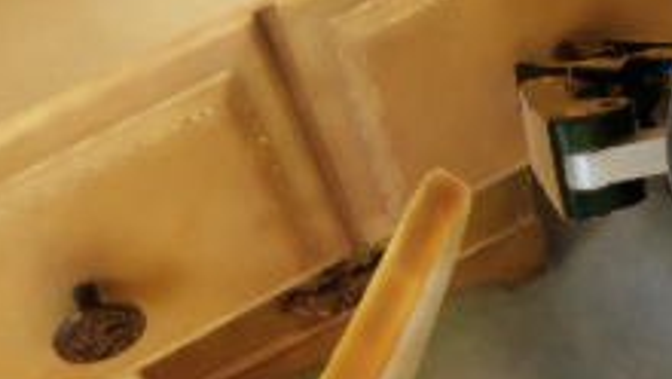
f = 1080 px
1. How far is point column 224, row 123 from where the picture was taken?
A: 678 millimetres
B: 331 millimetres
B
2. Quick one: point column 642, row 227 nearer the lens than point column 584, row 108?
A: Yes
B: No
B
3. Quick one: depth of point column 642, row 7?
A: 379 millimetres
B: 769 millimetres
C: 540 millimetres
A
4. Measure the straight-line distance from point column 670, row 53 to point column 642, row 7.
A: 54 millimetres
B: 33 millimetres
C: 144 millimetres
D: 88 millimetres
D
5. Distance between point column 584, row 108 and point column 438, row 365 please
A: 503 millimetres
B: 792 millimetres
C: 1249 millimetres
D: 1969 millimetres
B
6. How much is the distance from point column 642, row 227 to point column 224, row 123?
A: 4872 millimetres
B: 1484 millimetres
C: 819 millimetres
D: 2689 millimetres
C
7. Is point column 533, row 282 less than 600 millimetres away from where the picture was taken?
A: No
B: Yes
A
